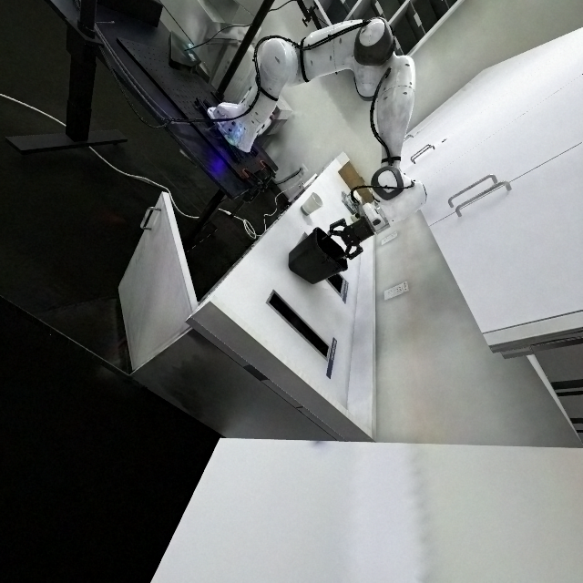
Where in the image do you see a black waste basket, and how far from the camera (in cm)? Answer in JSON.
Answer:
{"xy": [312, 251], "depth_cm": 75.2}

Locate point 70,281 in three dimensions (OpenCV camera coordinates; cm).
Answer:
(-106.6, -4.6, 101.9)

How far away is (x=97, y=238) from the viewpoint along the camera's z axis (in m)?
1.172

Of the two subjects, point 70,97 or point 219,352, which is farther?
point 70,97

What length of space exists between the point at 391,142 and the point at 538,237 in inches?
22.03

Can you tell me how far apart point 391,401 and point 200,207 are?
6.232 ft

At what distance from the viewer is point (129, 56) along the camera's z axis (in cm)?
78.0

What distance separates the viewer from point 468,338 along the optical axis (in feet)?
2.112

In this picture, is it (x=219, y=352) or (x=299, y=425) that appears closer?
(x=219, y=352)

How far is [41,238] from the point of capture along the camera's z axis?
3.317 feet

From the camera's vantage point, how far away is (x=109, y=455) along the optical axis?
0.880 meters

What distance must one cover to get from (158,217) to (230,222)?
1396 mm

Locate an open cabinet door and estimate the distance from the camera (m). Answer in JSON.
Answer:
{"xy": [150, 268], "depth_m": 0.734}

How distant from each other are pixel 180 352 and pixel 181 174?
1.775 metres

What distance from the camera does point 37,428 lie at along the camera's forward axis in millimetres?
786

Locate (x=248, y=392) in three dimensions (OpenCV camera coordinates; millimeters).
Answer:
(-136, 317, 665)

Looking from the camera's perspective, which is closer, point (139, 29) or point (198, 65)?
point (139, 29)

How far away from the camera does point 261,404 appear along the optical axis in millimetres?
698

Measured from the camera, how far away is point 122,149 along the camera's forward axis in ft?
4.945
